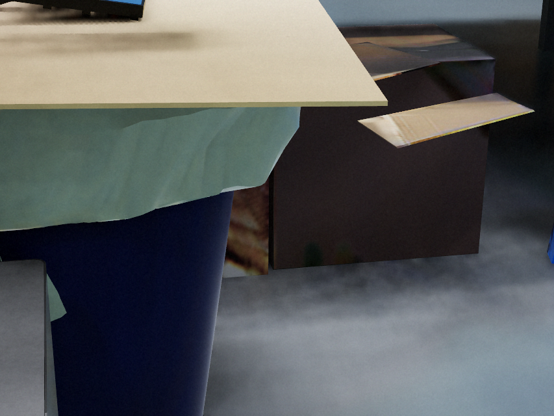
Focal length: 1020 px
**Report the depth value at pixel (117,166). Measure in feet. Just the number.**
3.0

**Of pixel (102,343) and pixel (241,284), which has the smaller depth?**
pixel (102,343)

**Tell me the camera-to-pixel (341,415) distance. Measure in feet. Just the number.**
4.0

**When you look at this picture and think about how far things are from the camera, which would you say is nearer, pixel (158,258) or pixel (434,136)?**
pixel (158,258)

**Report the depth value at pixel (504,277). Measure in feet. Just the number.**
5.2

